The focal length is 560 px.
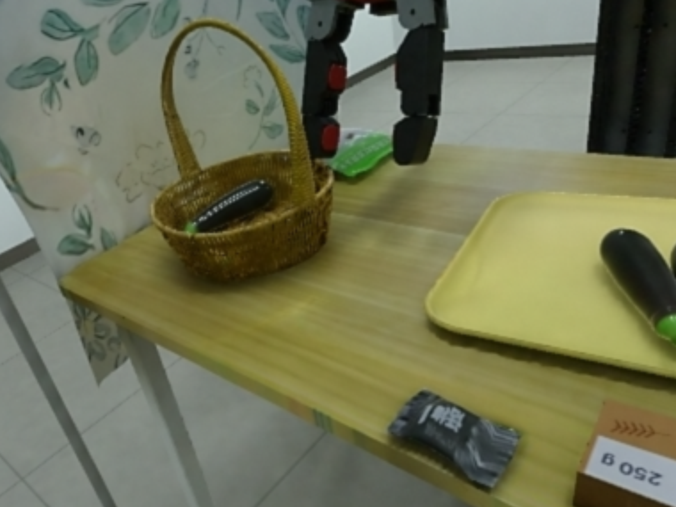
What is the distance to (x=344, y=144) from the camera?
97.8 cm

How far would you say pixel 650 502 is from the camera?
0.360 meters

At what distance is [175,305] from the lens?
0.674 m

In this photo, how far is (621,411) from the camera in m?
0.417

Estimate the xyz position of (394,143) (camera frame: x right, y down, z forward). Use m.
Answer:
(0.057, -0.124, 0.661)

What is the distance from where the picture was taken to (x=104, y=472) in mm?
1389

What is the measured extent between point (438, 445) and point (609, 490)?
0.108 meters

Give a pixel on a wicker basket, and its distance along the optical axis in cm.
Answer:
(257, 228), 64.4 cm

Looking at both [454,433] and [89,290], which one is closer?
[454,433]

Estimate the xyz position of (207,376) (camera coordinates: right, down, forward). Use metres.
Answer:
(-0.413, 0.380, 1.687)

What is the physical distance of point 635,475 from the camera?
1.222 ft

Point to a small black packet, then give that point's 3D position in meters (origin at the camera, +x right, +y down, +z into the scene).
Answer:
[415, 420], at (0.057, 0.132, 0.453)

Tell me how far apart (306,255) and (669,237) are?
0.392 metres

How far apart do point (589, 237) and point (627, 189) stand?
0.140 m

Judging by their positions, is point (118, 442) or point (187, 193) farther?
point (118, 442)

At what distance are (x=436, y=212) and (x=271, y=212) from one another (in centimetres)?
23.8

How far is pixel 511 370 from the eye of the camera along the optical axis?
1.687 ft

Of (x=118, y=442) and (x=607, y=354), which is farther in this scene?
(x=118, y=442)

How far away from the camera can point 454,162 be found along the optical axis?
0.940 meters
